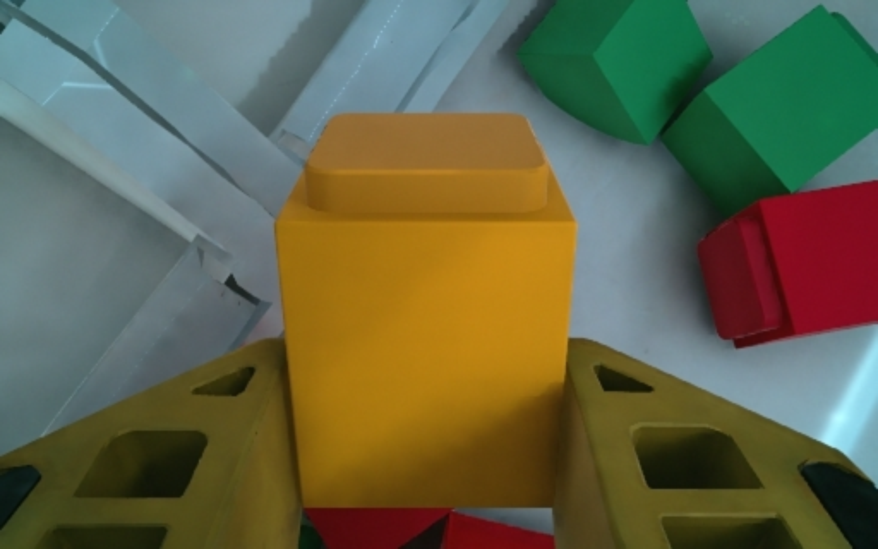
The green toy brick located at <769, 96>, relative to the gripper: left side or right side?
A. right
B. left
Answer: A.
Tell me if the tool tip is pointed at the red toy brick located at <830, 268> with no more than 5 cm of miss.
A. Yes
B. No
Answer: B.
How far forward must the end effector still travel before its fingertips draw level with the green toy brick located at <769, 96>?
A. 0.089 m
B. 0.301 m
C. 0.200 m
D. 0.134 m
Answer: A.
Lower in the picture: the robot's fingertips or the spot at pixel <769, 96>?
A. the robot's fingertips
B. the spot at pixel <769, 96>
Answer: A.
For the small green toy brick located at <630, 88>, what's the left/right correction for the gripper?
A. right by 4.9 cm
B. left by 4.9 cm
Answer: A.
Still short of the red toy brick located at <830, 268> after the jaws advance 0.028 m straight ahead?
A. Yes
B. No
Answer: A.
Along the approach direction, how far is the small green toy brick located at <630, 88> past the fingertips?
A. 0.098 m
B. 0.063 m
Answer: A.
